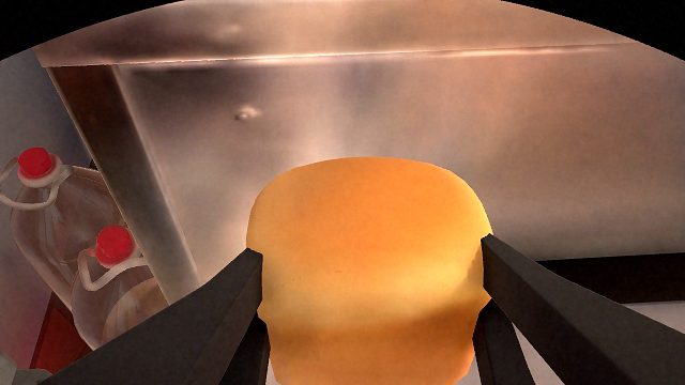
Query: Along the viewing direction, how far away is the spot at (450, 203)?
Result: Close to 0.12 m.
Query: Along the viewing direction, how far away is the spot at (344, 251)?
Result: Close to 0.11 m.
Query: Along the viewing direction, how far away is the spot at (288, 267)?
Result: Close to 0.11 m.
Query: Along the viewing direction, how far away is the spot at (2, 380)?
Result: Close to 0.50 m.
Query: Along the viewing direction, how far away is the spot at (355, 356)?
Result: Close to 0.13 m.
Query: Along the viewing direction, how far away is the spot at (448, 382)?
Result: Close to 0.14 m.
Query: Depth reading at the spot at (378, 241)?
Result: It's about 0.11 m away.
